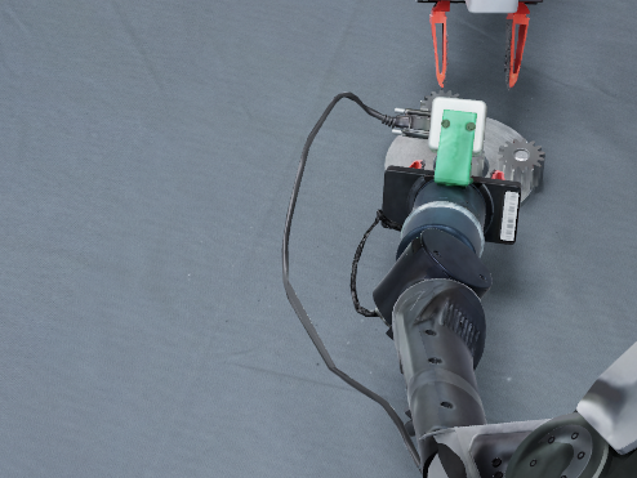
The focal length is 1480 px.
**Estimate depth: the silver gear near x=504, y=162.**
about 1.31 m

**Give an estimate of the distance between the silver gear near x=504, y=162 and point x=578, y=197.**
about 0.07 m

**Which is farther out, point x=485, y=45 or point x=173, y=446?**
point x=485, y=45

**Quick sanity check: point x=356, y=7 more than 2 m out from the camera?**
nope

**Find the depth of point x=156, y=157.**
about 1.38 m

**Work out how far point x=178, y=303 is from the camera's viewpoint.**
about 1.26 m

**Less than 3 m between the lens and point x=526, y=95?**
yep

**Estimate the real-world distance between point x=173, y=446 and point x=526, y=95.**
about 0.50 m

